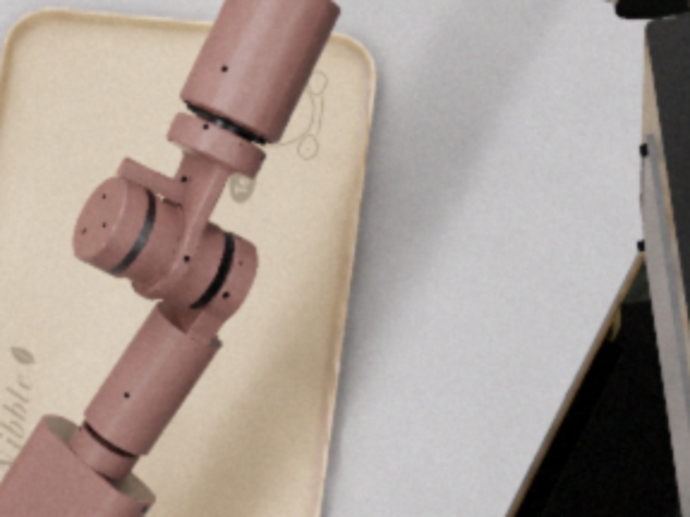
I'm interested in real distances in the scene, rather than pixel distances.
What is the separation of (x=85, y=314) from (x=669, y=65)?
2.410 ft

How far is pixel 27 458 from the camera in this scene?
209.4 cm

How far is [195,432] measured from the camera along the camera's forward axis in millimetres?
2277

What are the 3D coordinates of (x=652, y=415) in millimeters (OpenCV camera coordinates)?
(234, 119, 2552)

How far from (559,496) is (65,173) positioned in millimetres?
470

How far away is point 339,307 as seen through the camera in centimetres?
229.6

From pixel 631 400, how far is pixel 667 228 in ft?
2.844

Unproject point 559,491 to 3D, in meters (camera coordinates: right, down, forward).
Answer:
(0.162, 0.176, 2.539)

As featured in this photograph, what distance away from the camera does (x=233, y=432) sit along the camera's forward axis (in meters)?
2.275

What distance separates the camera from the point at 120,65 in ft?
7.761

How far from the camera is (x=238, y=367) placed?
90.13 inches

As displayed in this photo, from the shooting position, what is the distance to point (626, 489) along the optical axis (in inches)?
99.83

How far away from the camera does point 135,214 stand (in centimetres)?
200.2

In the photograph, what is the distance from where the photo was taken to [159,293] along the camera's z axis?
2025mm

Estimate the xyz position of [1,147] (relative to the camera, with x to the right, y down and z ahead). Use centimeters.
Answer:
(-23.9, -7.7, 235.2)
